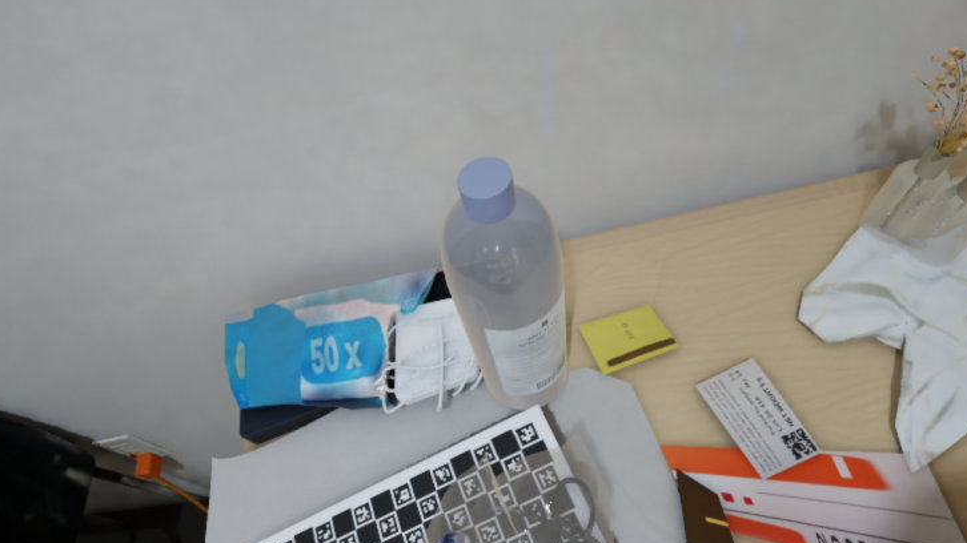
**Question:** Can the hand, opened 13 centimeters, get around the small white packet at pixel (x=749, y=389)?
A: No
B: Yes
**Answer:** B: Yes

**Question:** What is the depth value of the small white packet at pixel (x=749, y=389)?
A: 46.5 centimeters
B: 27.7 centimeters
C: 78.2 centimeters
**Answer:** A: 46.5 centimeters

